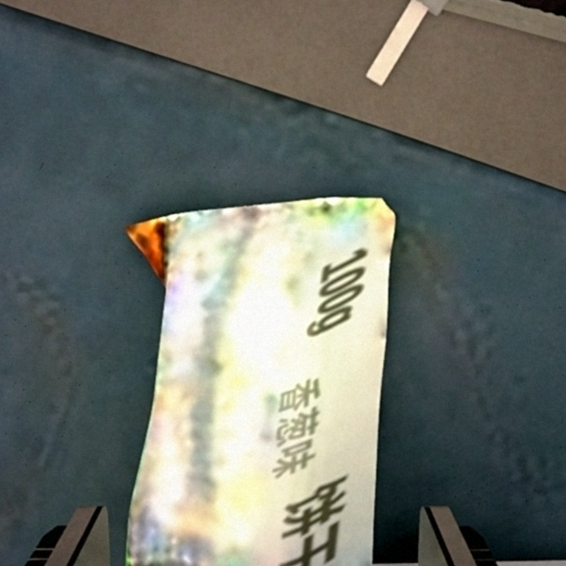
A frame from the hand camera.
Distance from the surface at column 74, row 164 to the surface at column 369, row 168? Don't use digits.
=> one hundred seventeen millimetres
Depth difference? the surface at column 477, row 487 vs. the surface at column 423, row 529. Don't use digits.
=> ninety-four millimetres
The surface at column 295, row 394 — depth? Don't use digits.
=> two hundred twenty-six millimetres
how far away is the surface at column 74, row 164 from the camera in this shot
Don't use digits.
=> two hundred sixty-one millimetres
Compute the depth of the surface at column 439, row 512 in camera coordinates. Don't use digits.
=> one hundred seventy-two millimetres
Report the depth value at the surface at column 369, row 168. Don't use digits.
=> two hundred sixty-two millimetres
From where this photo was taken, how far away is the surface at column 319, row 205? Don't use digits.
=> two hundred forty-five millimetres
